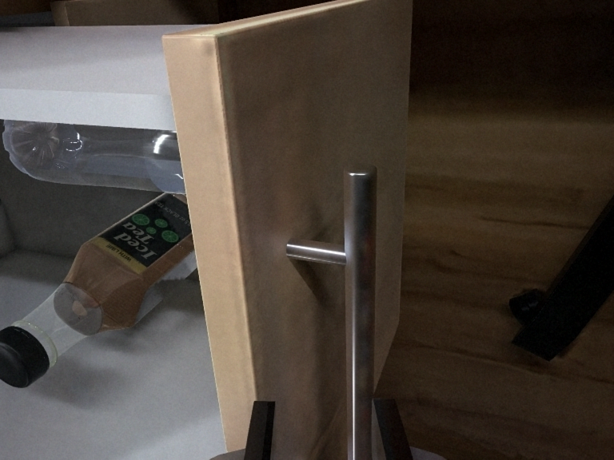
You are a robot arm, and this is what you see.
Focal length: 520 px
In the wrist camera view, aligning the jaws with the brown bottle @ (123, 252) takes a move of 14.8 cm left and 0.7 cm up.
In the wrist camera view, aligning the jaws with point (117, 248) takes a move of 15.3 cm left and 1.0 cm up.
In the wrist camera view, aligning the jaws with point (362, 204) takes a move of 1.4 cm right and 7.3 cm up.
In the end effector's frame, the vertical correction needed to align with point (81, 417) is 10.6 cm down.
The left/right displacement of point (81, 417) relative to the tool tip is 17.0 cm left.
